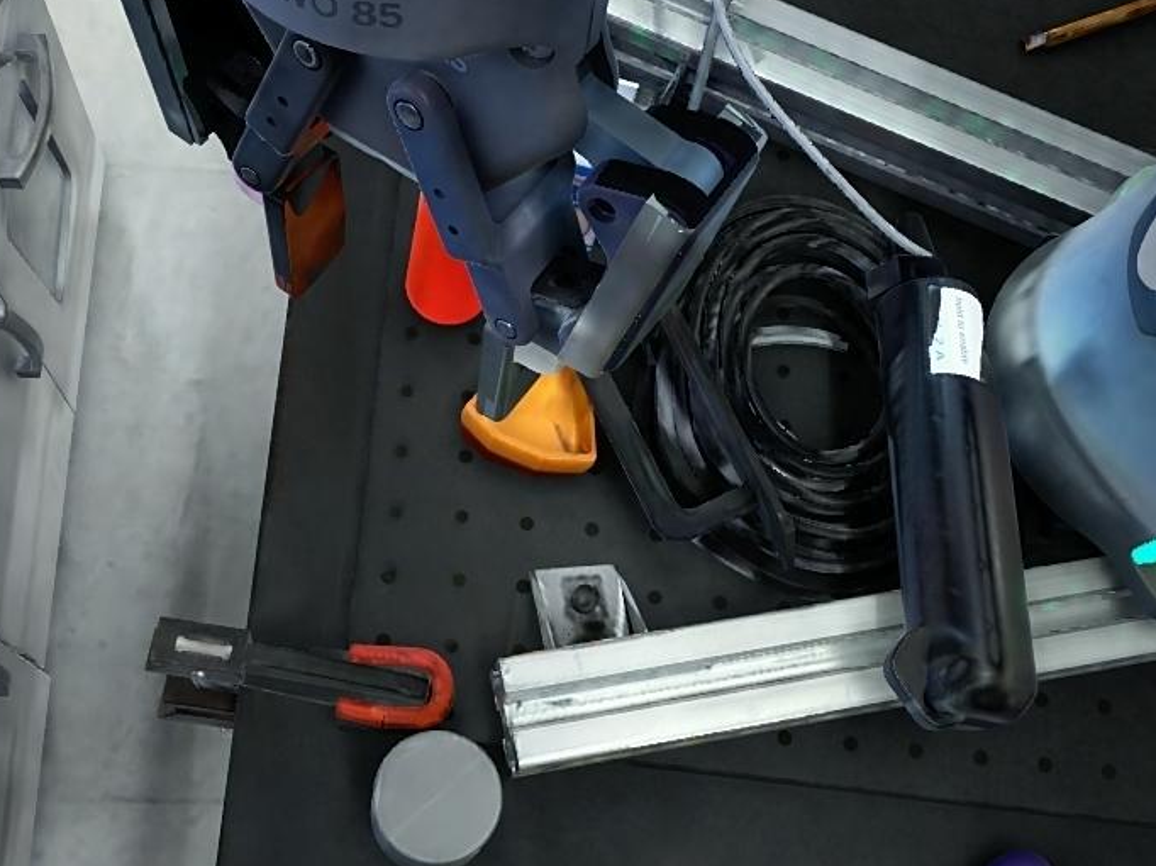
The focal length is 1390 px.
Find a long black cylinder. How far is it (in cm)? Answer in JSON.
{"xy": [946, 658], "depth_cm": 46.1}
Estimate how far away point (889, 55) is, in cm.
58.1
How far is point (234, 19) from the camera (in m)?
0.314
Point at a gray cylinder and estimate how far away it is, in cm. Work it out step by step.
Location: (431, 814)
Edge pixels: (371, 802), (501, 802)
Span in the image = 501 - 371 = 130 px
Physical span ≈ 4.3 cm
Depth = focal length · physical span / span in the image = 1390 · 4.3 / 130 = 46.0 cm
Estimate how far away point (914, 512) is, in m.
0.490
